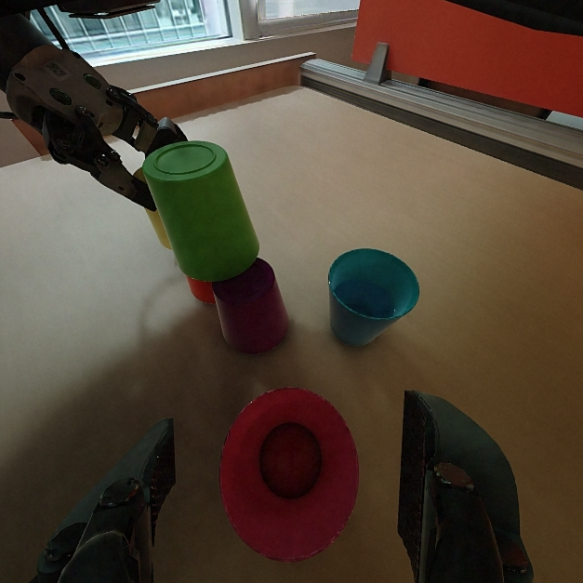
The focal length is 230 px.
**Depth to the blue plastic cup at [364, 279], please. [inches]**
9.6in.

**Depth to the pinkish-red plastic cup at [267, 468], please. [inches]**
7.4in.

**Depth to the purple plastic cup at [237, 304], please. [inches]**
7.2in.

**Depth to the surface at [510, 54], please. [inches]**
16.7in.

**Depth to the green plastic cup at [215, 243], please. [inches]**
6.6in.

